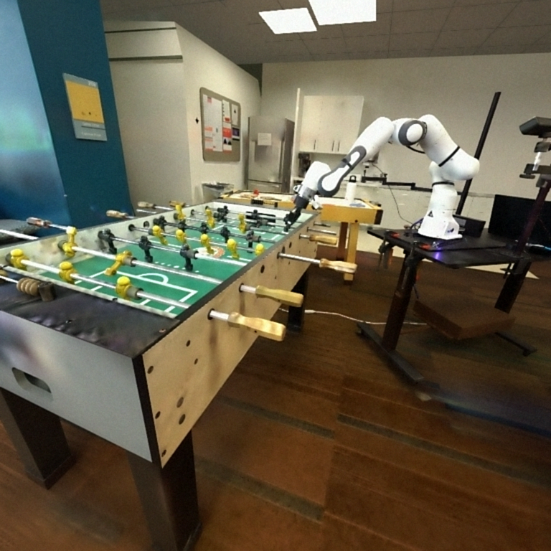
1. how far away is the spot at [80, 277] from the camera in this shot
~72.0 cm
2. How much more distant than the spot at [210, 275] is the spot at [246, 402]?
~39.1 cm
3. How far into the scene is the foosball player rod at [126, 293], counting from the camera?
~66.2 cm
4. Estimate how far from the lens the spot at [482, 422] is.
~134.5 cm
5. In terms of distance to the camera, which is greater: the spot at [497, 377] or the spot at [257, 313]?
the spot at [497, 377]
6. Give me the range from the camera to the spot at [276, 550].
~86.3 cm
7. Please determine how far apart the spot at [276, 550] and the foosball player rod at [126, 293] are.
~94.2 cm
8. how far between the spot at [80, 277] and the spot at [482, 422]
~183.5 cm
